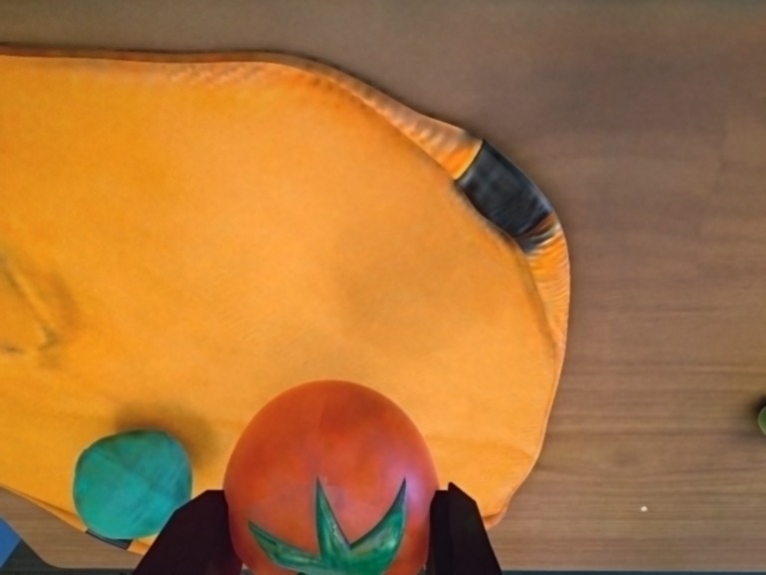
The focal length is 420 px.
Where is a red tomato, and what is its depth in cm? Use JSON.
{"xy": [374, 477], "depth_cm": 9.4}
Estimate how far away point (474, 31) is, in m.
0.13
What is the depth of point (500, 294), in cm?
16.9
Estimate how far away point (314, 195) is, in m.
0.15
